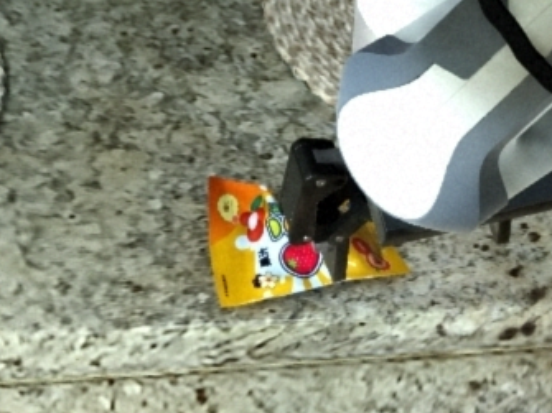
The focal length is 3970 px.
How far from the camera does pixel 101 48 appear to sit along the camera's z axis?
2468 millimetres

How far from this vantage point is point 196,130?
7.854 feet

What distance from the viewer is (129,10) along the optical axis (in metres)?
2.50

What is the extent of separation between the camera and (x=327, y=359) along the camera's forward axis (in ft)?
7.40

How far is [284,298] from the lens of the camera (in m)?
2.26

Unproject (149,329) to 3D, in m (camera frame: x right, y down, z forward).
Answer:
(-0.072, 0.070, 2.240)

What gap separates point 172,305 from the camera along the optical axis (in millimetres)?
2255

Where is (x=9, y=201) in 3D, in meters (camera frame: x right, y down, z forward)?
(-0.157, -0.003, 2.339)

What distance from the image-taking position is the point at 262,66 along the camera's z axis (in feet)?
8.03

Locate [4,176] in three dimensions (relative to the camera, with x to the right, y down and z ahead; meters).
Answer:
(-0.161, -0.018, 2.359)

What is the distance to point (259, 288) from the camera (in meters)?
2.25

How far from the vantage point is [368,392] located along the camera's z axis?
2.29 m
